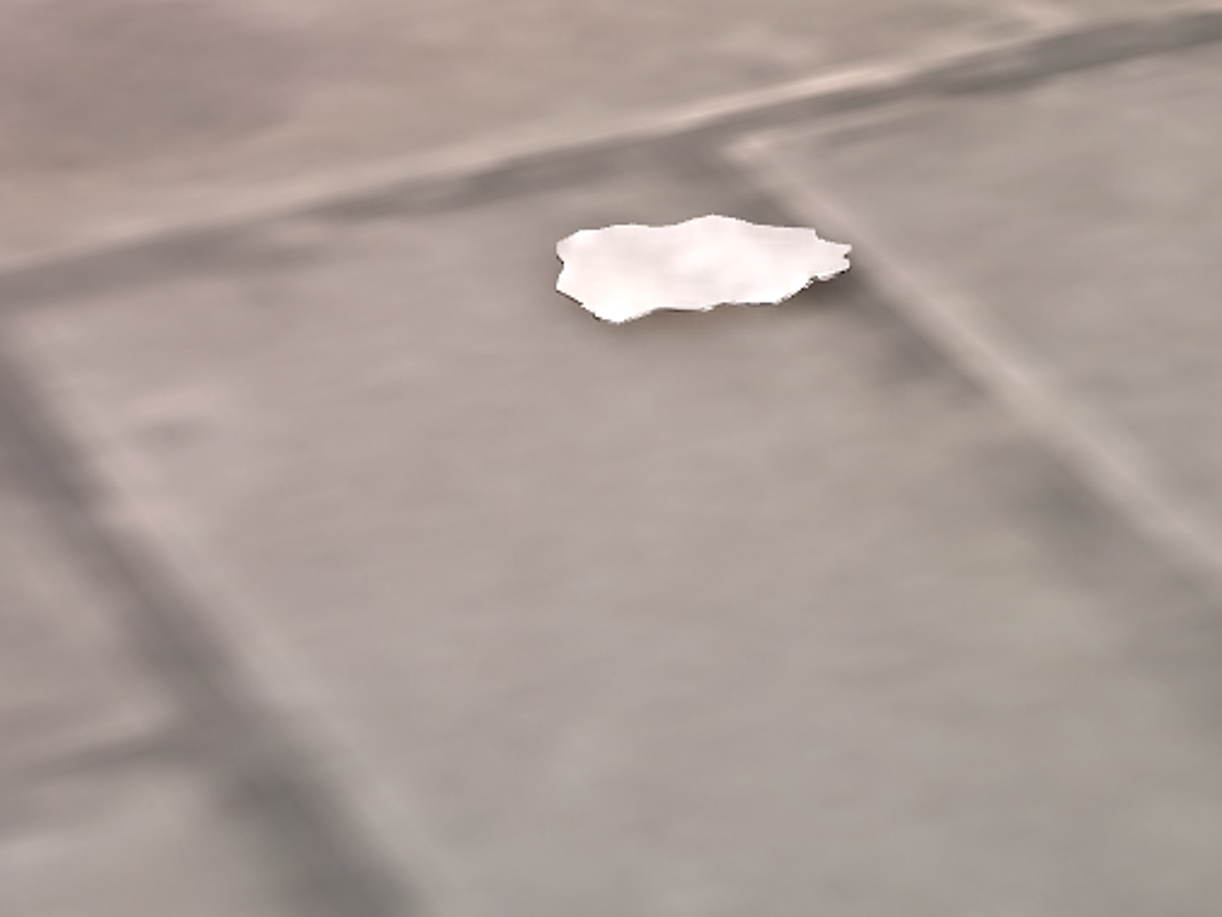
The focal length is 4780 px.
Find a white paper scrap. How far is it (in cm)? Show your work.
Position in the image: (661, 260)
Edge pixels: (559, 280), (851, 250)
Size in pixels = sqrt((851 - 559)^2 + (280 - 250)^2) = 294 px
Real size ≈ 3.5 cm
Depth = focal length * real size / size in pixels = 4780 * 3.5 / 294 = 56.9 cm
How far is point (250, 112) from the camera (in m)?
0.596
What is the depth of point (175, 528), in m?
0.508
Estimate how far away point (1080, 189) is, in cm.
57.7
